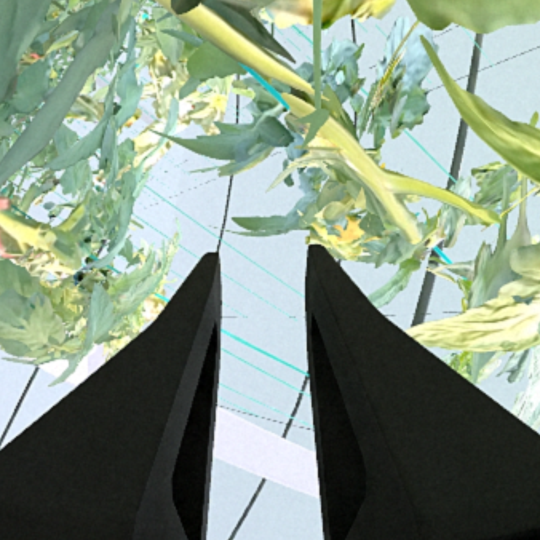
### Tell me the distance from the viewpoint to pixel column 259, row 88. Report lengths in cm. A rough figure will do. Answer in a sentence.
The camera is separated from pixel column 259, row 88 by 38cm.

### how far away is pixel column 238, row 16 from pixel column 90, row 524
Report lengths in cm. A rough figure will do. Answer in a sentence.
The actual distance between pixel column 90, row 524 and pixel column 238, row 16 is close to 24cm.

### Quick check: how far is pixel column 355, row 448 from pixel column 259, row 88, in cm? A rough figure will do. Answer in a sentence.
The segment joining pixel column 355, row 448 and pixel column 259, row 88 has a length of 33cm.

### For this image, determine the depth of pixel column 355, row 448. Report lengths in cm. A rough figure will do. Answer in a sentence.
Pixel column 355, row 448 lies at roughly 10cm from the camera.

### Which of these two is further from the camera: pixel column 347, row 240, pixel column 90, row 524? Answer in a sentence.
Comparing pixel column 90, row 524 and pixel column 347, row 240, the more distant object is pixel column 347, row 240.

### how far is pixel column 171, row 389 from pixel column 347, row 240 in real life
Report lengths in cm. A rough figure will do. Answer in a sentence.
The Euclidean distance from pixel column 347, row 240 to pixel column 171, row 389 measures 29cm.

